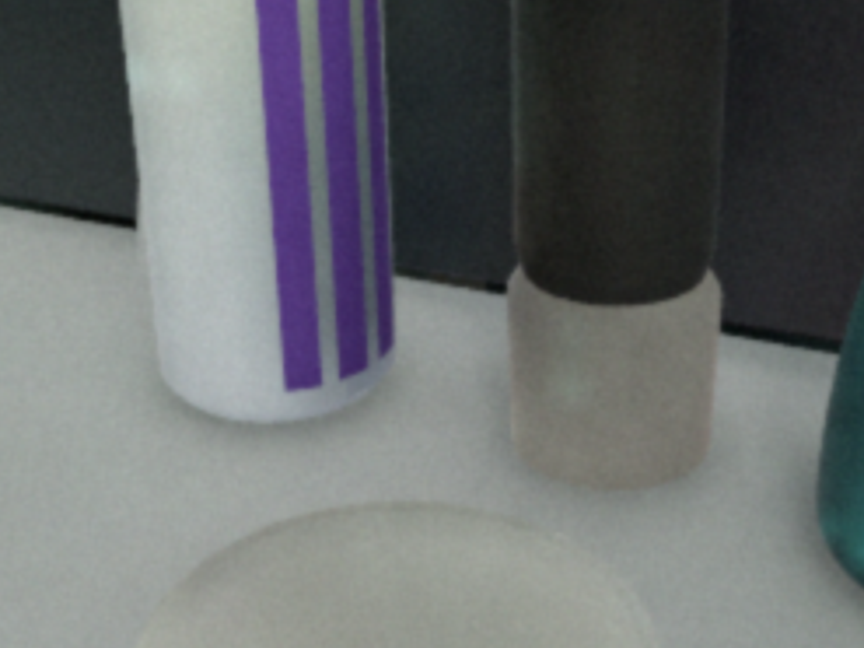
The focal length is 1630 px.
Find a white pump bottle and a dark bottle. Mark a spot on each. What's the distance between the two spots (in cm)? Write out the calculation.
White pump bottle: at (288, 22), depth ~ 41.1 cm
Dark bottle: at (592, 246), depth ~ 39.7 cm
Difference in the image plane ~ 9.4 cm
Depth difference = 41.1 - 39.7 = 1.4 cm
Distance = sqrt(difference in the image plane**2 + depth difference**2) = sqrt(9.4**2 + 1.4**2) = 9.5 cm
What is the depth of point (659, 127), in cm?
38.3
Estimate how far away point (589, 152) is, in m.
0.387
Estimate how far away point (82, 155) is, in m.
0.559
